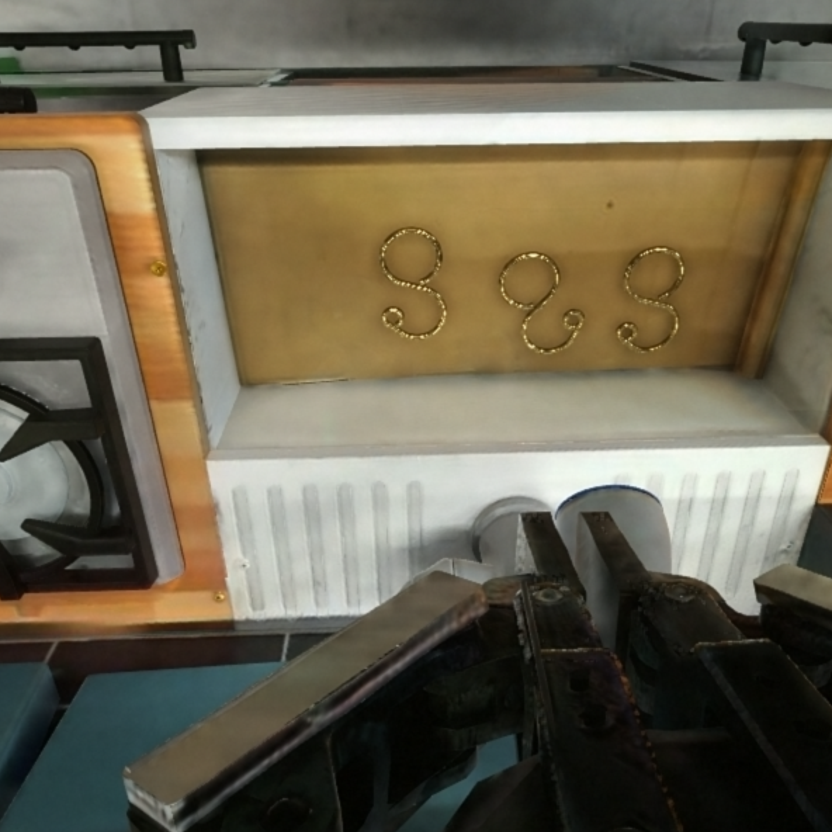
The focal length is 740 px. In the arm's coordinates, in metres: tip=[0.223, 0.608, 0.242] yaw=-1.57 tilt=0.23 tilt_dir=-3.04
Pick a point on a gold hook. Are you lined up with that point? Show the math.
Gold hook: pixel (384, 248)
Spot straight below the gripper: (464, 232)
Offset right in the image ≈ -0.045 m
Offset up in the image ≈ -0.006 m
Image right, in the arm's axes = (cos(yaw), sin(yaw)) = (cos(-1.57), sin(-1.57)) = (0.001, -1.000)
Image up, in the arm's axes = (-sin(yaw), cos(yaw)) = (1.000, 0.001)
Move = offset right × image right + offset up × image up = -0.045 × (0.001, -1.000) + (-0.006) × (1.000, 0.001) = (-0.006, 0.045) m
Target = tip + move = (0.223, 0.608) + (-0.006, 0.045) = (0.217, 0.653) m
Distance to move = √((-0.006)² + 0.045²) = 0.045 m
Lined up (within 0.02 m)? 0.045 ≥ 0.02, so no
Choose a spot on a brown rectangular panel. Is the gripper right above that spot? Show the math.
Brown rectangular panel: pixel (284, 276)
Spot straight below the gripper: (464, 232)
Offset right in the image ≈ -0.103 m
Offset up in the image ≈ -0.023 m
Image right, in the arm's axes = (cos(yaw), sin(yaw)) = (cos(-1.57), sin(-1.57)) = (0.001, -1.000)
Image up, in the arm's axes = (-sin(yaw), cos(yaw)) = (1.000, 0.001)
Move = offset right × image right + offset up × image up = -0.103 × (0.001, -1.000) + (-0.023) × (1.000, 0.001) = (-0.023, 0.103) m
Target = tip + move = (0.223, 0.608) + (-0.023, 0.103) = (0.200, 0.711) m
Distance to move = √((-0.023)² + 0.103²) = 0.106 m
Lined up (within 0.02 m)? 0.106 ≥ 0.02, so no
